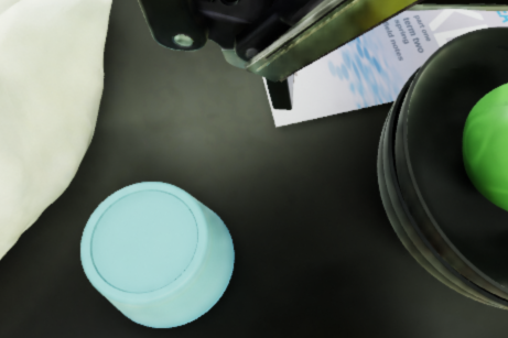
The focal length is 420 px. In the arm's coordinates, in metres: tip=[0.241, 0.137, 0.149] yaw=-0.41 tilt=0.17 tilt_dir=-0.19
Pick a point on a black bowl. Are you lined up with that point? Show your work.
Black bowl: at (381, 181)
Spot straight below the gripper: (330, 194)
Error right in the image ≈ 0.022 m
Error up in the image ≈ -0.005 m, after correcting for the viewing angle (in raw pixels, the point is above the landing spot)
Image right, in the arm's axes = (cos(yaw), sin(yaw)) = (cos(-0.41), sin(-0.41)) = (0.917, -0.399)
Image up, in the arm's axes = (-sin(yaw), cos(yaw)) = (0.399, 0.917)
Move = error right × image right + error up × image up = 0.022 × (0.917, -0.399) + (-0.005) × (0.399, 0.917) = (0.018, -0.013) m
New position = tip + move = (0.241, 0.137) + (0.018, -0.013) = (0.259, 0.124) m
Distance to move = √(0.018² + (-0.013)²) = 0.022 m
Lined up (within 0.02 m)? 0.022 ≥ 0.02, so no
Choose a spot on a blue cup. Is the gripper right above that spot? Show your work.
Blue cup: at (143, 226)
Spot straight below the gripper: (330, 194)
Error right in the image ≈ -0.103 m
Error up in the image ≈ -0.045 m
Image right, in the arm's axes = (cos(yaw), sin(yaw)) = (cos(-0.41), sin(-0.41)) = (0.917, -0.399)
Image up, in the arm's axes = (-sin(yaw), cos(yaw)) = (0.399, 0.917)
Move = error right × image right + error up × image up = -0.103 × (0.917, -0.399) + (-0.045) × (0.399, 0.917) = (-0.112, 0.000) m
New position = tip + move = (0.241, 0.137) + (-0.112, 0.000) = (0.129, 0.137) m
Distance to move = √((-0.112)² + 0.000²) = 0.112 m
Lined up (within 0.02 m)? 0.112 ≥ 0.02, so no
